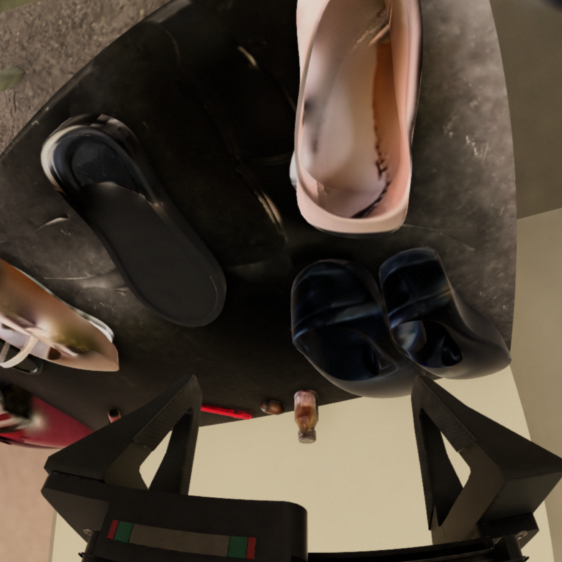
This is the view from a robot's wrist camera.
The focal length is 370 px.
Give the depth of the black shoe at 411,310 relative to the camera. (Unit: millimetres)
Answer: 297 mm
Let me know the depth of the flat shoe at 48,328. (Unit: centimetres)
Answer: 35.0 cm
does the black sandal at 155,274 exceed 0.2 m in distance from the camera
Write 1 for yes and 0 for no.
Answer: 1
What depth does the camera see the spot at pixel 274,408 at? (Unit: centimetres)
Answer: 56.1 cm
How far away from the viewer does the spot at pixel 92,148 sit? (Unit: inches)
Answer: 9.2 in
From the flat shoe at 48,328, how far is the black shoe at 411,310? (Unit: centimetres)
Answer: 37.0 cm
